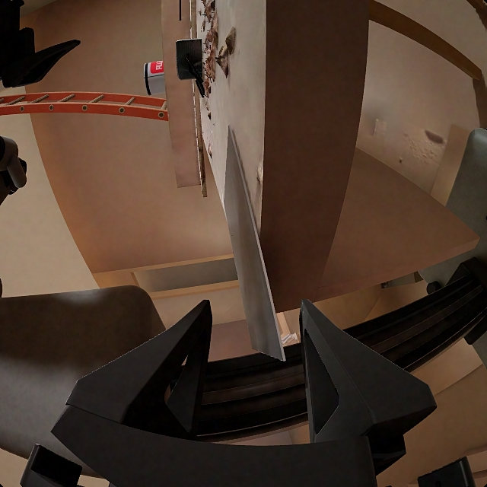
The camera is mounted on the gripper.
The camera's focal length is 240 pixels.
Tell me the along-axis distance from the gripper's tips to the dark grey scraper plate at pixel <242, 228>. 37 mm.
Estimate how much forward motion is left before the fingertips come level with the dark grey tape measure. 291 mm.
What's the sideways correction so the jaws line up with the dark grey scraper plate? Left: 9 mm.
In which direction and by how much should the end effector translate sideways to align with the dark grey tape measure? Left: 103 mm.
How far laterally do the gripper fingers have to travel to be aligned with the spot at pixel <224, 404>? Left: 29 mm.
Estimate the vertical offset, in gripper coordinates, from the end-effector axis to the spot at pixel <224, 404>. Down: 177 mm.
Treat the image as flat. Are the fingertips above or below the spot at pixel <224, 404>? Above.
